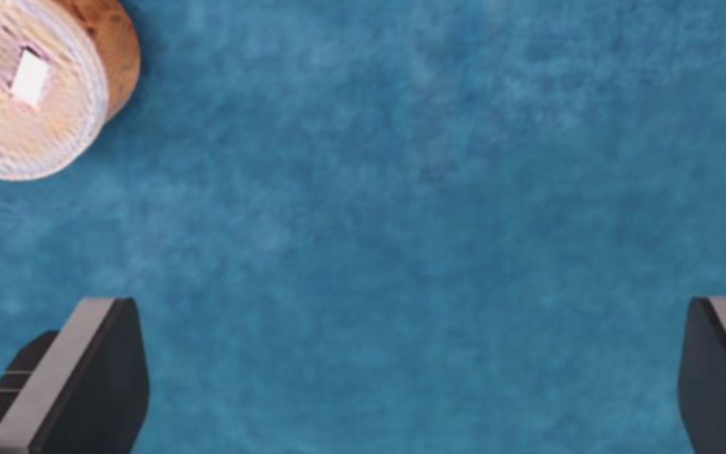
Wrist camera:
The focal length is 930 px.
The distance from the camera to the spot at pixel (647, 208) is 45.5 centimeters.
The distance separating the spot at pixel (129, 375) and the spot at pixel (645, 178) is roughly 35.4 centimeters.
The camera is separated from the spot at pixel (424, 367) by 51.2 centimeters.
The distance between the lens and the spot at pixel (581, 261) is 47.2 centimeters.
